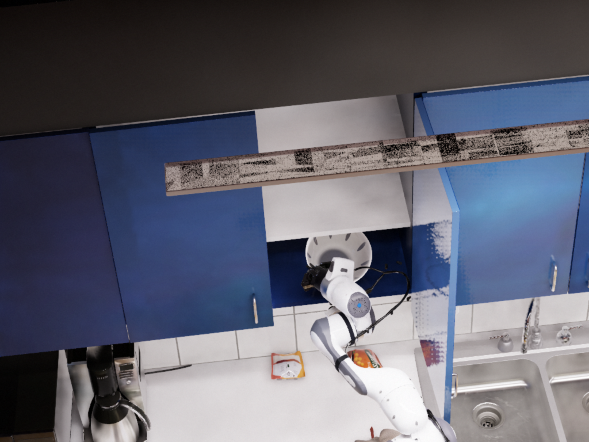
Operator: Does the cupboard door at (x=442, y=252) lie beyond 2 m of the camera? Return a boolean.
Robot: True
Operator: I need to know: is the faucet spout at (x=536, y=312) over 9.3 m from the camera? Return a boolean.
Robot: False
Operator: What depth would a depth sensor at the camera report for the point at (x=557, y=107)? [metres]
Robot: 3.86 m
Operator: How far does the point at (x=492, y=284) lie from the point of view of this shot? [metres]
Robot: 4.32 m
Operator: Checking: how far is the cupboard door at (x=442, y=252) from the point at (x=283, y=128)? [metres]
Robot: 0.67 m
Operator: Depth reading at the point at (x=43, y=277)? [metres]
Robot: 4.11 m
